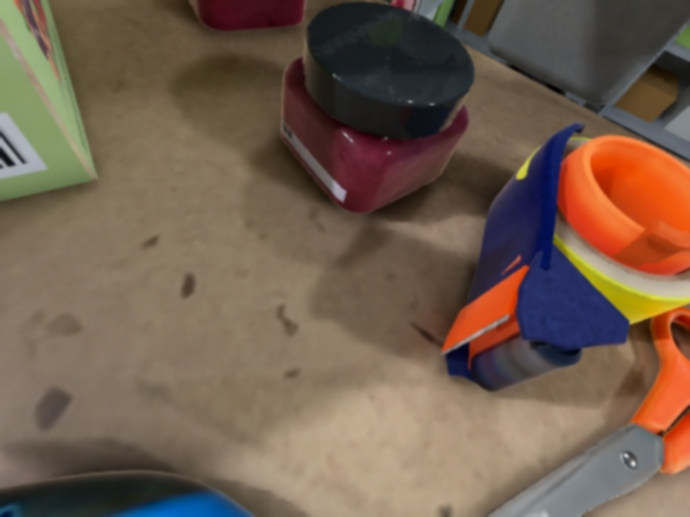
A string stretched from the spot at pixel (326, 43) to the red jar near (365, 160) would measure 5.6 cm.
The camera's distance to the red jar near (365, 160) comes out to 17.2 cm.
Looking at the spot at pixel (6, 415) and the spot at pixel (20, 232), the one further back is the spot at pixel (20, 232).
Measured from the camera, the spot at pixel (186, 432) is 14.0 cm away.
